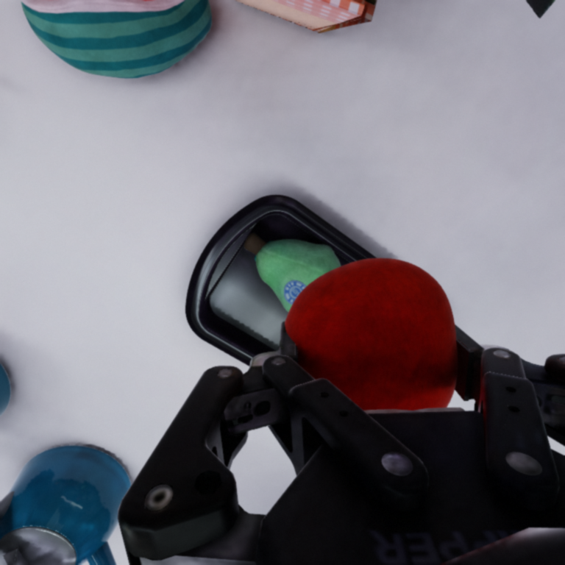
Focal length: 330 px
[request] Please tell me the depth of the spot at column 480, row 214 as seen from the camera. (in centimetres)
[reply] 32.4
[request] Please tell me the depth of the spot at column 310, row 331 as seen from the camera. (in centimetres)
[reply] 13.1
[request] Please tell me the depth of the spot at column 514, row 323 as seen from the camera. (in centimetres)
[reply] 36.0
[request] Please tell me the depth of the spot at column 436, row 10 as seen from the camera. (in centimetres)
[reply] 27.3
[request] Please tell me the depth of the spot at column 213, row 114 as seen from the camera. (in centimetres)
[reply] 28.5
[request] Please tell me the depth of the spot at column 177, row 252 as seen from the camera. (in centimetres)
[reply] 31.7
